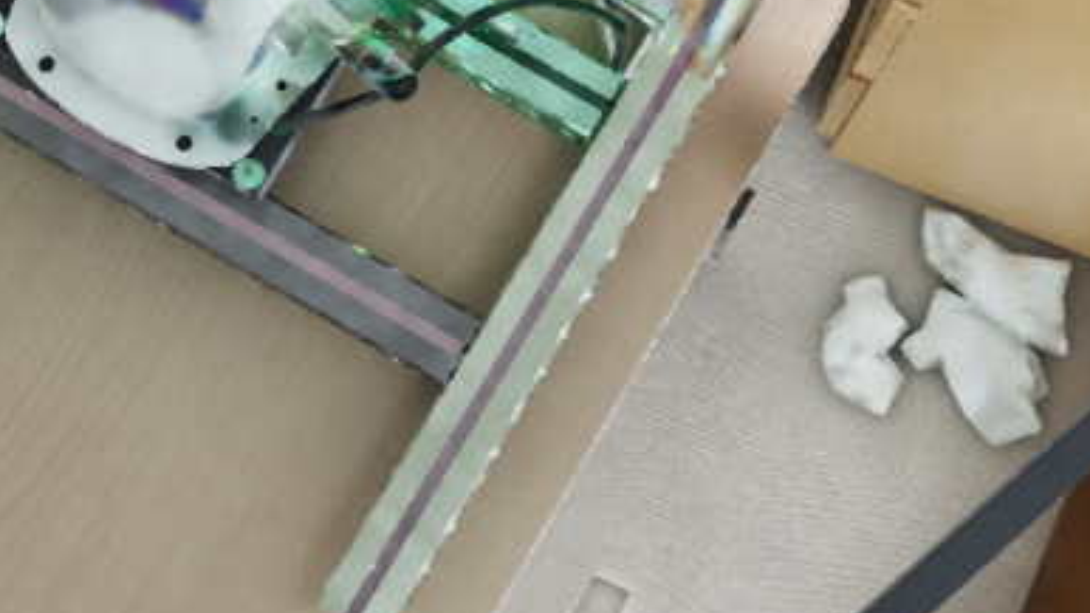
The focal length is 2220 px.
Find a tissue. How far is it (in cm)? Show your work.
Location: (859, 365)
Edges: (857, 403), (870, 277)
Size in pixels = √((870 − 857)² + (403 − 277)²) = 127 px
Real size ≈ 11.2 cm
Depth = focal length × real size / size in pixels = 2220 × 11.2 / 127 = 195.8 cm
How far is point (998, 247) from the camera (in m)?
1.98
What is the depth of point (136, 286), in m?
1.16
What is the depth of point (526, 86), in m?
1.16
